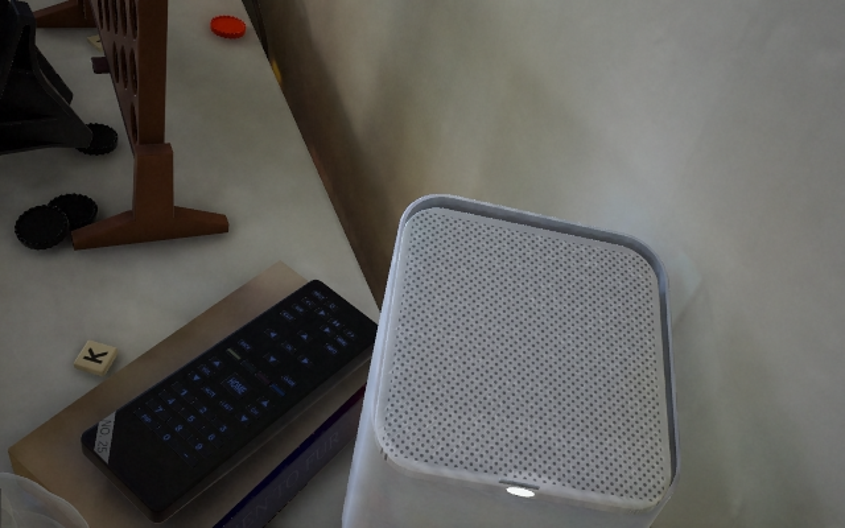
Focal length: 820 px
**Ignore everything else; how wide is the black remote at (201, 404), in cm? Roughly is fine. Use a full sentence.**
The black remote at (201, 404) is approximately 6 centimetres in width.

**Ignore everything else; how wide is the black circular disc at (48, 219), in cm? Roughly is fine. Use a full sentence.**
The black circular disc at (48, 219) is approximately 3 centimetres in width.

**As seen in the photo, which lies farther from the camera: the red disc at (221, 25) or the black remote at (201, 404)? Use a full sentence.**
As for the red disc at (221, 25) and the black remote at (201, 404), the farther away is the red disc.

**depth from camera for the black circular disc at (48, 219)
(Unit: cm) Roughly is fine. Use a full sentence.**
The camera is separated from the black circular disc at (48, 219) by 52 centimetres.

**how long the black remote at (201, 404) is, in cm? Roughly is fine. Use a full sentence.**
A ruler laid along the black remote at (201, 404) would read about 16 centimetres.

